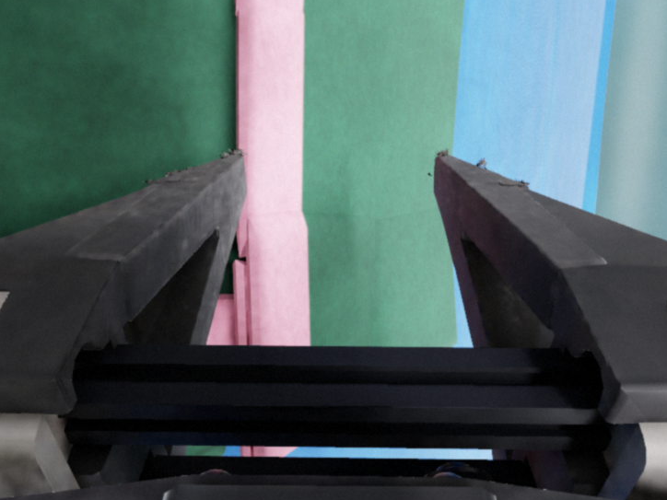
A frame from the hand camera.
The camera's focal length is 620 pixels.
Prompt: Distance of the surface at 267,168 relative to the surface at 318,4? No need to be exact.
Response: Measured point to point, the surface at 318,4 and the surface at 267,168 are 6cm apart.

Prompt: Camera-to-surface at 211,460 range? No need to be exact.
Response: Measured from the camera, the surface at 211,460 is 11cm away.

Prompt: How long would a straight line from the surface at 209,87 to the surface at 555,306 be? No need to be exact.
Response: Taking depth into account, the surface at 209,87 and the surface at 555,306 are 11cm apart.

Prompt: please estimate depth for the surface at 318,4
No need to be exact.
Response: The surface at 318,4 lies at roughly 19cm from the camera.

